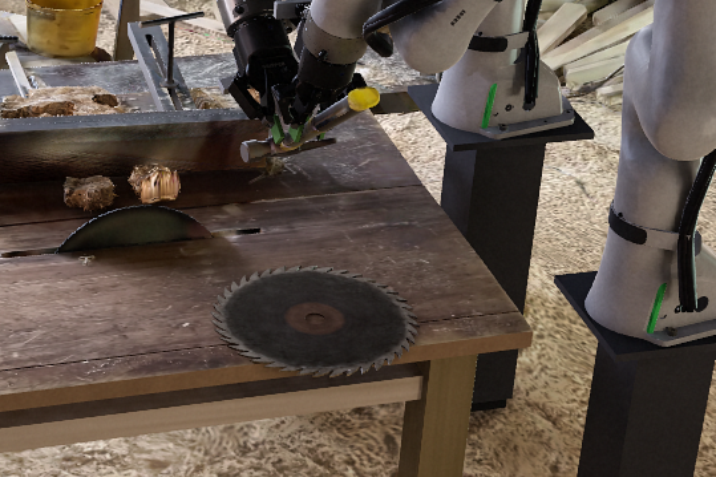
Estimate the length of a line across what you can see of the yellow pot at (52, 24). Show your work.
Actual span ≈ 13.9 cm
Edge pixels: (26, 21), (99, 21)
Apparent span = 99 − 26 = 73 px
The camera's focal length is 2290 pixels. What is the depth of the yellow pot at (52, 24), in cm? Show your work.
Depth = focal length × actual span / apparent span = 2290 × 13.9 / 73 = 436.0 cm
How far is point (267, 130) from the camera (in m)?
3.39
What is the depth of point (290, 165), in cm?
344.0
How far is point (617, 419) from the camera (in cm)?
315.4
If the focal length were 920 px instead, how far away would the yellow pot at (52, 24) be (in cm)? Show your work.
Depth = focal length × actual span / apparent span = 920 × 13.9 / 73 = 175.2 cm
